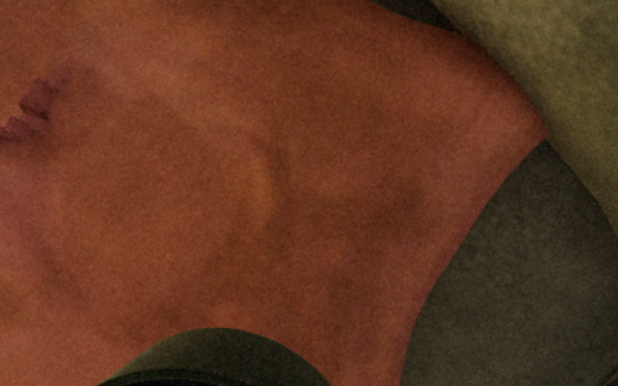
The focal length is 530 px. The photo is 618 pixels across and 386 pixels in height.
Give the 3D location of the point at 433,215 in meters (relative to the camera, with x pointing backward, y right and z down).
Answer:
(-0.302, 0.072, 0.014)

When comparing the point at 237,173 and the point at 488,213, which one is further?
the point at 488,213

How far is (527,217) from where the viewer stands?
39.8cm

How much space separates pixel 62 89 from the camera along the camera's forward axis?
0.296 metres

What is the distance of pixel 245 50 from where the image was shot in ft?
0.962

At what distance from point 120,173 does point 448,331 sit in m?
0.265

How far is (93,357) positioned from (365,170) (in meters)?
0.180

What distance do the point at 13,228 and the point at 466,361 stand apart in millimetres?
327

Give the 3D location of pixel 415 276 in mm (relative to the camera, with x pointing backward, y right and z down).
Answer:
(-307, 64, 50)

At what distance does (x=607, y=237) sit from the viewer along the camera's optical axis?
40.2cm

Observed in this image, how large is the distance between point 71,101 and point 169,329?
13.5cm

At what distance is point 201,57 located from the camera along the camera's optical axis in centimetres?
29.4

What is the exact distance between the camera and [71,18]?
0.294 m

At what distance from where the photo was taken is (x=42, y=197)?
0.301 metres

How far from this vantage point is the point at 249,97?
293 mm

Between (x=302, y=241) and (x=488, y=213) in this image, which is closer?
(x=302, y=241)
